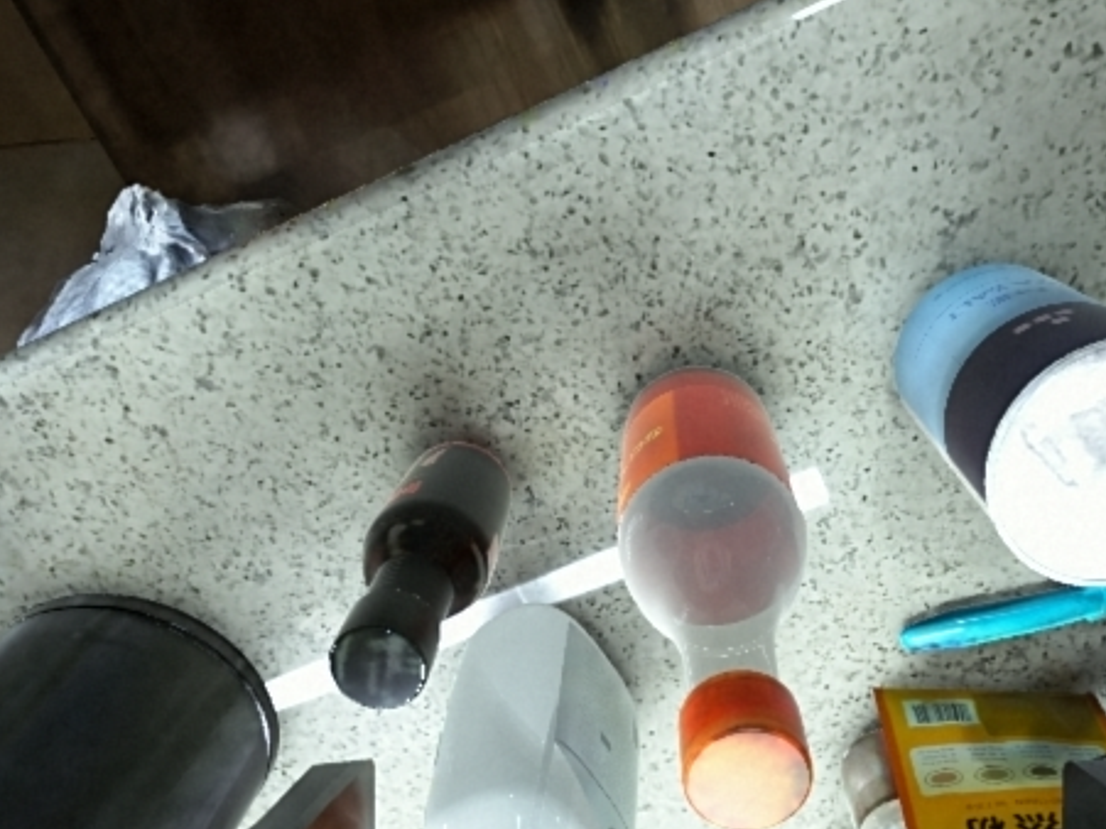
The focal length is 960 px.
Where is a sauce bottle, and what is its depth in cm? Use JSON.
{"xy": [695, 491], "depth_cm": 30.6}
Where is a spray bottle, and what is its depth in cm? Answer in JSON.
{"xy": [521, 773], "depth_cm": 36.5}
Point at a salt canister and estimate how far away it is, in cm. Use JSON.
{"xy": [1060, 396], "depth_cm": 29.8}
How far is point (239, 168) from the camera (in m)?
1.22
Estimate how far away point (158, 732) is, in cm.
42.3
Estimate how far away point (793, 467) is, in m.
0.45
